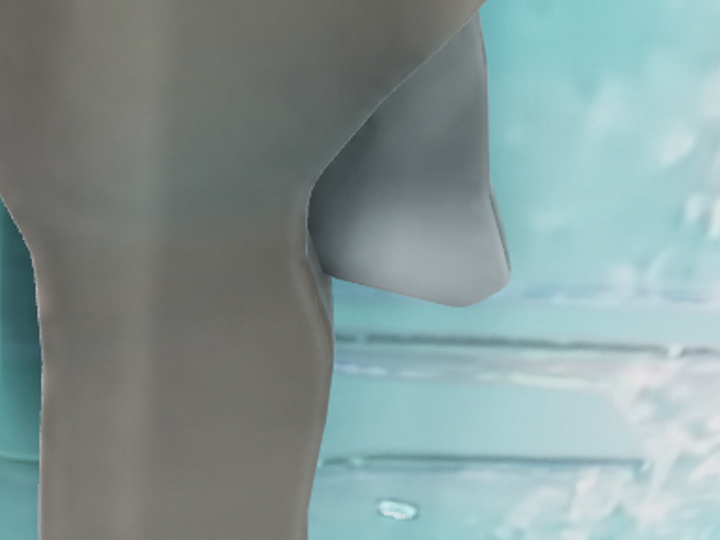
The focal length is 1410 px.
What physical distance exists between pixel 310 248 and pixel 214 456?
1.23 inches

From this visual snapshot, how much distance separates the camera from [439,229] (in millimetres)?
159

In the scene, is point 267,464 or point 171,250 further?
point 267,464

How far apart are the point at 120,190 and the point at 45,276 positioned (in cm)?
1.5

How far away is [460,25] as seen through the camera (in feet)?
0.434

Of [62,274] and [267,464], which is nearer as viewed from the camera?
[62,274]

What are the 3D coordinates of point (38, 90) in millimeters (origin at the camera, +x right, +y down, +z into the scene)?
(-31, -17, 135)

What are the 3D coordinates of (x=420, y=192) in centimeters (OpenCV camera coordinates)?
(0.7, -0.8, 15.6)

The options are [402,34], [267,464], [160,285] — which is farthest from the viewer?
[267,464]

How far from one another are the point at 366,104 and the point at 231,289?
2.8cm

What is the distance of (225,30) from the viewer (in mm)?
131

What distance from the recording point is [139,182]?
0.467ft

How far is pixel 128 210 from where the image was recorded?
5.70 inches

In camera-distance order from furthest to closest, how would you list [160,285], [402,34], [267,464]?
[267,464]
[160,285]
[402,34]

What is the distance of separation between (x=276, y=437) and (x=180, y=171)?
0.042 metres

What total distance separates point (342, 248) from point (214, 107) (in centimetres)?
3.0

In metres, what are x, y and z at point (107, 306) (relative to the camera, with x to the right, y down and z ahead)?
(-0.028, 0.004, 0.154)

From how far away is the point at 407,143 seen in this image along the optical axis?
151 millimetres

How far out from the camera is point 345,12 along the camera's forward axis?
0.130m

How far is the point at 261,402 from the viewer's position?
165 mm

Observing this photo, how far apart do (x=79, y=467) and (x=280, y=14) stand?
6.9cm

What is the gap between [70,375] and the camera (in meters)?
0.161
